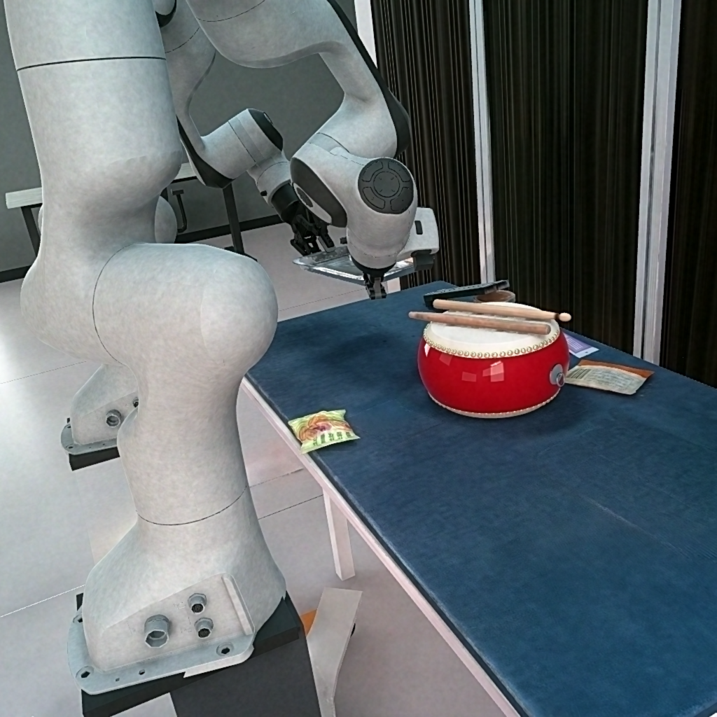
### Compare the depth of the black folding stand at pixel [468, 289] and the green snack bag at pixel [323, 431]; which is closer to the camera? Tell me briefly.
The green snack bag is the nearer one.

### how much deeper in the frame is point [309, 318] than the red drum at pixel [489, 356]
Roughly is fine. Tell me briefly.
59 cm more distance.

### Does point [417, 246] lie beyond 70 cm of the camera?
Yes

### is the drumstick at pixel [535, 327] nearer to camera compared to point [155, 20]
No

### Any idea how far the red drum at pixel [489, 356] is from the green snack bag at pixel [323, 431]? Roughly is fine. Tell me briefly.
approx 27 cm

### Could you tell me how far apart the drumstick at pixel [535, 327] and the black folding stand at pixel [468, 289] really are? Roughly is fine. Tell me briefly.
Somewhere around 38 cm.

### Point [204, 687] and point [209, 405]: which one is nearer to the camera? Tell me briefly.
Point [209, 405] sits closer.

